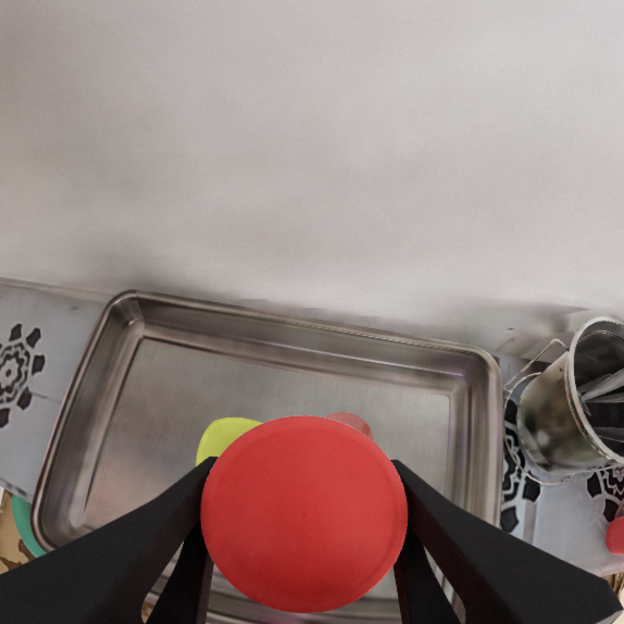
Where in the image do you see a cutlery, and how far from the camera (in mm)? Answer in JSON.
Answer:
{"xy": [622, 433], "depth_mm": 273}

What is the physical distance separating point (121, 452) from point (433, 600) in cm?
38.9

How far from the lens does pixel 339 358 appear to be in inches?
16.64

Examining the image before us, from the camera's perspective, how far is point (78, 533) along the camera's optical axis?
0.975 ft

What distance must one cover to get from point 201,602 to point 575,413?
0.33 m

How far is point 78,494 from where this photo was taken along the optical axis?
0.32 metres

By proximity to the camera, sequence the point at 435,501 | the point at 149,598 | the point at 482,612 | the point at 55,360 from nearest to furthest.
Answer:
the point at 482,612 < the point at 435,501 < the point at 149,598 < the point at 55,360

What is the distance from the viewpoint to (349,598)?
0.07 metres

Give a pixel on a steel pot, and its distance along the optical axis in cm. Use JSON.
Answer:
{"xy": [552, 409], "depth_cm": 29.4}

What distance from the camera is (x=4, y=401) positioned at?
0.37 meters

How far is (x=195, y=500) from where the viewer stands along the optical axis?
76 millimetres

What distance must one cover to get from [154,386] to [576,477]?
54.5 cm

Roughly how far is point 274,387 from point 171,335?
5.99 inches

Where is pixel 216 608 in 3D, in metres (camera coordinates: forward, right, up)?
(0.250, -0.093, -0.278)

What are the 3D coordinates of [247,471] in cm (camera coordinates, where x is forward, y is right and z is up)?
(8.1, -1.6, -3.9)

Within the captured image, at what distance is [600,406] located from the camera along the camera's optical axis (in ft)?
1.15

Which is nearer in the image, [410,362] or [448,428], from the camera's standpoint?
[448,428]

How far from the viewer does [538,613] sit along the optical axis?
0.097ft

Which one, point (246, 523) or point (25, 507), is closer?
point (246, 523)
